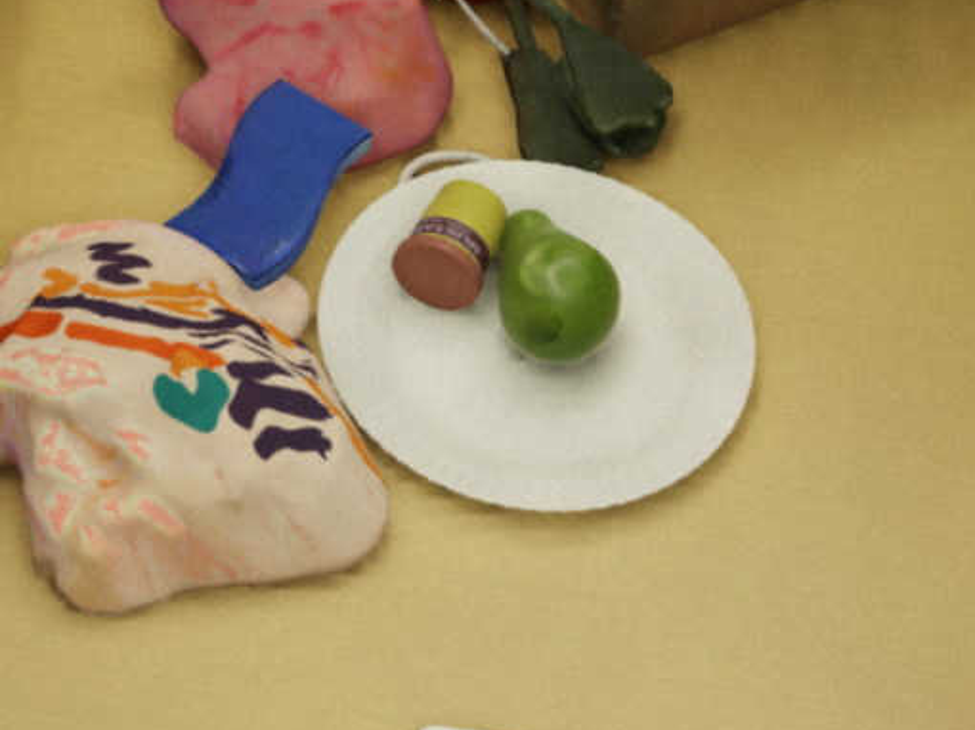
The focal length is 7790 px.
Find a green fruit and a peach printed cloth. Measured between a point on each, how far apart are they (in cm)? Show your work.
Green fruit: pixel (553, 316), depth: about 403.9 cm
Peach printed cloth: pixel (134, 402), depth: about 393.2 cm
Offset in the image plane: about 21.0 cm
Depth offset = 403.9 - 393.2 = 10.7 cm
Distance = sqrt(offset in the image plane^2 + depth offset^2) = sqrt(21.0^2 + 10.7^2) = 23.6 cm
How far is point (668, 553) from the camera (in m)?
4.025
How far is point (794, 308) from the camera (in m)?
4.134
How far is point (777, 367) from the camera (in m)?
4.109
